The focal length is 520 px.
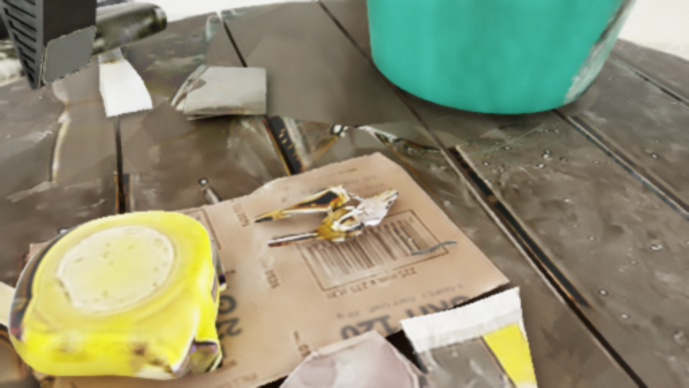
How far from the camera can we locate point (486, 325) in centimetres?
24.3

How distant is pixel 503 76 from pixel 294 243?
7.82 inches

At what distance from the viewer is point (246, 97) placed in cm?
40.4

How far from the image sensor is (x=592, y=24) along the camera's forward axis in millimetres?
347

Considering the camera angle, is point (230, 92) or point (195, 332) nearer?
point (195, 332)

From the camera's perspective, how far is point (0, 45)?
20.5 cm

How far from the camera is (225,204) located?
0.310 metres

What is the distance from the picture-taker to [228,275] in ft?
0.856

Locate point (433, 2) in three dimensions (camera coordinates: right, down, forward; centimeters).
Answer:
(6.0, -12.8, 34.8)

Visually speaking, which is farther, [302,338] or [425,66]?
[425,66]

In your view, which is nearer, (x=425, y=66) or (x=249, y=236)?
(x=249, y=236)

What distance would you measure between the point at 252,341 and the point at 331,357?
3.7cm

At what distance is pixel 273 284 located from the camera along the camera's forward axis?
256mm

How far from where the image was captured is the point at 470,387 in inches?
8.52

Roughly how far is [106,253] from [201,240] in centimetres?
4.0

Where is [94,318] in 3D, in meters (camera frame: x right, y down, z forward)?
(-0.095, 0.048, 0.199)

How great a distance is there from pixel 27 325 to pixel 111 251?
0.042 metres
